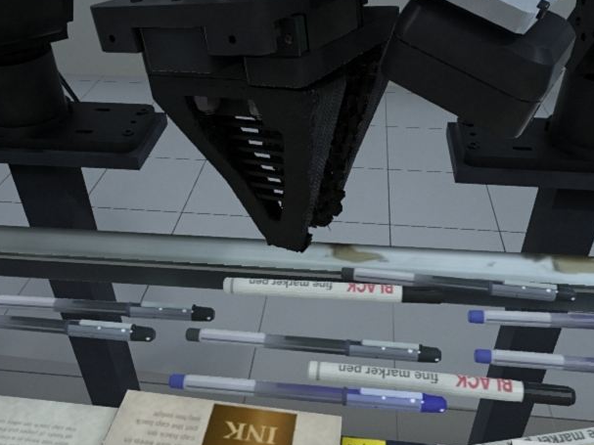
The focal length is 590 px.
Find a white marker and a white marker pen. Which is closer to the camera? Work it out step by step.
White marker: at (365, 289), depth ≈ 35.4 cm
White marker pen: at (426, 379), depth ≈ 30.0 cm
Compare the depths: 30.0 < 35.4
Closer to the camera: white marker pen
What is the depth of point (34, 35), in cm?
44.2
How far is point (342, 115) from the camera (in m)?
0.22
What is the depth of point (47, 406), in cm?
26.6
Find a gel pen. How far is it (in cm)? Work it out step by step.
Pixel: (205, 334)
Edges: (185, 334), (345, 347)
Span in pixels = √((345 − 185)² + (347 − 334)²) = 161 px
True span ≈ 8.8 cm
Depth = focal length × true span ÷ span in pixels = 590 × 8.8 ÷ 161 = 32.2 cm
